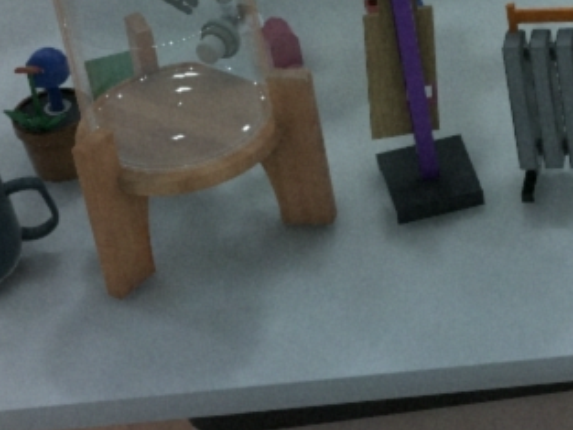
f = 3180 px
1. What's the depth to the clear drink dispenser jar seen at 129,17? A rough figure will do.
~2.3 m.
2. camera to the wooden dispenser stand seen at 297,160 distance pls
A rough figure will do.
~2.5 m.
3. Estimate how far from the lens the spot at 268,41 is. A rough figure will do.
~2.7 m.
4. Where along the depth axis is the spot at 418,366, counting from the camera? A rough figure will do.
~2.3 m.
